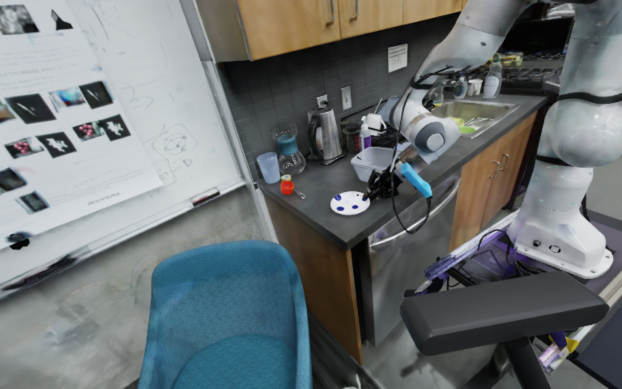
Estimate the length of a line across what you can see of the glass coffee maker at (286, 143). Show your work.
Actual size ≈ 23.5 cm
Edges: (282, 124), (294, 174)
Apparent size = sqrt((294 - 282)^2 + (174 - 124)^2) = 51 px
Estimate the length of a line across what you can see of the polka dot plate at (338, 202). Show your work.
Actual size ≈ 14.0 cm
Edges: (330, 203), (370, 203)
Apparent size = 370 - 330 = 40 px
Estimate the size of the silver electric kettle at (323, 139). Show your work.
Actual size ≈ 24.1 cm
Edges: (316, 107), (328, 159)
Apparent size = sqrt((328 - 316)^2 + (159 - 107)^2) = 53 px
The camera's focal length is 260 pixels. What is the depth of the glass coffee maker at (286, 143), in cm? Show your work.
Depth = focal length * actual size / apparent size = 260 * 23.5 / 51 = 119.8 cm
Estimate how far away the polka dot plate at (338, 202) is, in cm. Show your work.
Depth = focal length * actual size / apparent size = 260 * 14.0 / 40 = 91.0 cm
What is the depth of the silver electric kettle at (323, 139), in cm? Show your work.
Depth = focal length * actual size / apparent size = 260 * 24.1 / 53 = 118.2 cm
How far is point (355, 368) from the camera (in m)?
1.262
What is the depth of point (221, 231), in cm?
138.4
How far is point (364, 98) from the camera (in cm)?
145.8
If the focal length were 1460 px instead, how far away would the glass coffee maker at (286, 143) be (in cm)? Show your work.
Depth = focal length * actual size / apparent size = 1460 * 23.5 / 51 = 672.7 cm
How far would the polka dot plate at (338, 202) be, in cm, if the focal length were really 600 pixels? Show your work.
Depth = focal length * actual size / apparent size = 600 * 14.0 / 40 = 210.0 cm
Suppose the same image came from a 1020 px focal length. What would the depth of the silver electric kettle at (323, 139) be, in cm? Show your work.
Depth = focal length * actual size / apparent size = 1020 * 24.1 / 53 = 463.8 cm
